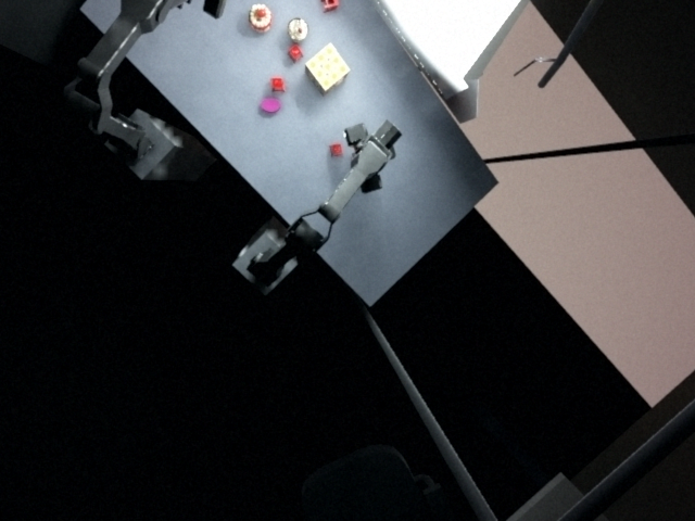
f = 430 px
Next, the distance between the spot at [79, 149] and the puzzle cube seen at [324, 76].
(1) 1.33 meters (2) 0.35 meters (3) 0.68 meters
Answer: 1
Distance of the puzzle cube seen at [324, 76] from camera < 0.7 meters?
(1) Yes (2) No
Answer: 2
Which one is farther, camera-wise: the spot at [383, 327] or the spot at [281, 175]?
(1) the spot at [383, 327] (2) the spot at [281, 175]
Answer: 1
